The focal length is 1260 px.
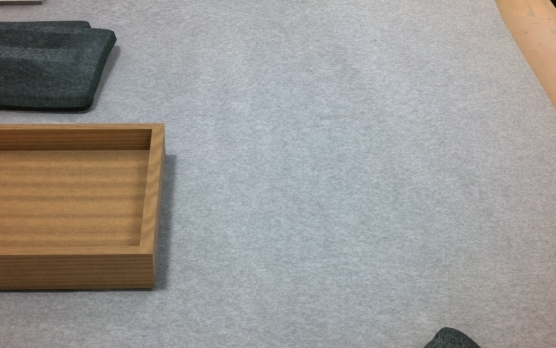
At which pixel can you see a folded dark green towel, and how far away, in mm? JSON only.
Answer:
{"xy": [60, 60], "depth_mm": 984}

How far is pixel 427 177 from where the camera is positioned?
0.874 m

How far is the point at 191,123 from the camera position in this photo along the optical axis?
3.070 ft

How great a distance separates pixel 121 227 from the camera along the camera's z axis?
2.616ft

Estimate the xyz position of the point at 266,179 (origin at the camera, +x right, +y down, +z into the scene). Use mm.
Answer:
(-8, 4, 869)

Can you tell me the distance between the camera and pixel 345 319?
735 millimetres

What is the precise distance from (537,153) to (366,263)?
191 mm

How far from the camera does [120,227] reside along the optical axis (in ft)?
2.616

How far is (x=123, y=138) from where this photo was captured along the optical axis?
876 mm

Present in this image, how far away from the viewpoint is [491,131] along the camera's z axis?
36.64 inches

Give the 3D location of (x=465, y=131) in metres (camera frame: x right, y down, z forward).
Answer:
(0.139, -0.031, 0.930)

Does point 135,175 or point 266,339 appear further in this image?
point 135,175

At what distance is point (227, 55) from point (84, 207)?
26.2 centimetres

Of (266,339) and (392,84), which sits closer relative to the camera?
(266,339)

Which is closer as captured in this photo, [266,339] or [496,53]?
[266,339]

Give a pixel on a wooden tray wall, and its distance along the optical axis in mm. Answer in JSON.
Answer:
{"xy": [20, 137], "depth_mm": 873}

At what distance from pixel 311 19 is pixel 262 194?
0.292 meters

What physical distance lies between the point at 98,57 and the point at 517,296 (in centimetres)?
40.6

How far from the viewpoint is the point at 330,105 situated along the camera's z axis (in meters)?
0.963
